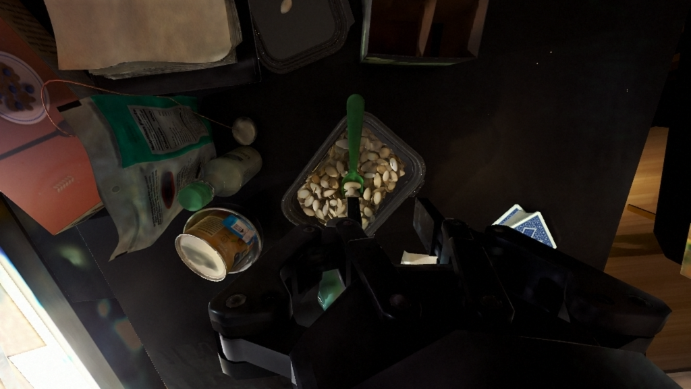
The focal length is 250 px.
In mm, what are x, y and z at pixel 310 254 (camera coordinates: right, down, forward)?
(-16, 27, 115)

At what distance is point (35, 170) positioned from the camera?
351 millimetres

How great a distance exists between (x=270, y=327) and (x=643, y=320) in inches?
4.20

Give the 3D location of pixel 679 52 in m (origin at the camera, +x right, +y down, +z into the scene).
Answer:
(1.184, -0.504, 0.901)

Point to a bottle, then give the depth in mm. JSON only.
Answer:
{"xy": [231, 165], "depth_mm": 305}

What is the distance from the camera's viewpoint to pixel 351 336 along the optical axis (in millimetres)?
67

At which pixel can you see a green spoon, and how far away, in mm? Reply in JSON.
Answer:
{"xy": [354, 115], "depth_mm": 307}

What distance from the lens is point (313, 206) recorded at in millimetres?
374

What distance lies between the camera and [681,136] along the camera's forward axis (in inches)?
16.46

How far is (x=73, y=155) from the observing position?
1.142 ft

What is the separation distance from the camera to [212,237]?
13.38 inches

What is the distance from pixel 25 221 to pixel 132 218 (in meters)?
0.91

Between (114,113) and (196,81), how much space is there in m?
0.13

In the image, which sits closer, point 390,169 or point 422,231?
point 422,231

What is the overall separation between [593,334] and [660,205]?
0.66 m

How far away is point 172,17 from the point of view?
25.9 centimetres

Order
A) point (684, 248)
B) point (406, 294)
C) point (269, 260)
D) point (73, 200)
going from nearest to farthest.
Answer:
1. point (406, 294)
2. point (269, 260)
3. point (73, 200)
4. point (684, 248)

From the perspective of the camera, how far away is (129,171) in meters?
0.23

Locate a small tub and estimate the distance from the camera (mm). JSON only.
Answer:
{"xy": [232, 245], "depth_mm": 355}

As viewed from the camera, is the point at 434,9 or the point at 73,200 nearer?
the point at 434,9
